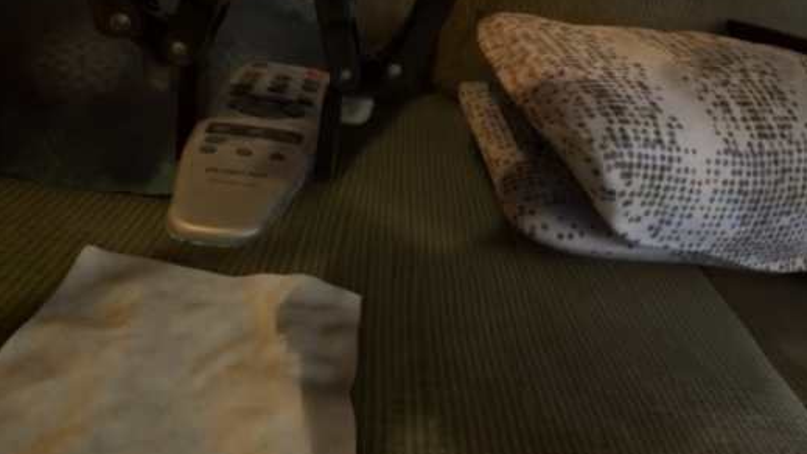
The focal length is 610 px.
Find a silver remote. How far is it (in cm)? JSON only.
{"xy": [226, 204], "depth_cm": 18.3}
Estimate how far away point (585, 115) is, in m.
0.395
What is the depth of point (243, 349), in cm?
31.1
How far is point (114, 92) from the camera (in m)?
0.414
